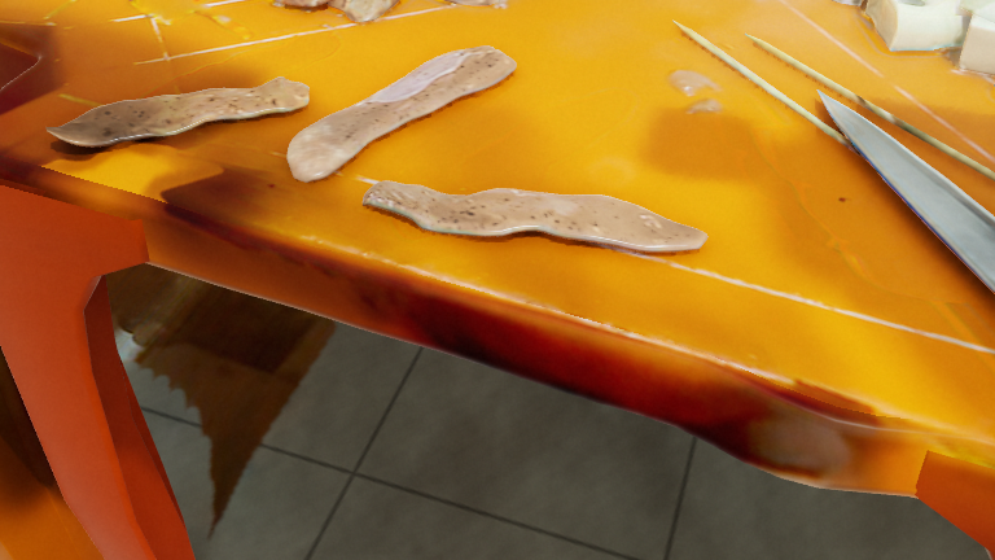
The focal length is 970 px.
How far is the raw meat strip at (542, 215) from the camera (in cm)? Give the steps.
True size ~ 13.6 cm
Edge pixels: (362, 199), (701, 230)
Size in pixels = sqrt((701 - 362)**2 + (230 - 199)**2) = 340 px
Distance from the camera = focal length * true size / size in pixels = 970 * 13.6 / 340 = 38.8 cm
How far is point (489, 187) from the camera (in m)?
0.407
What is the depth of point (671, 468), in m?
1.180
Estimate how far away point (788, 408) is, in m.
0.326
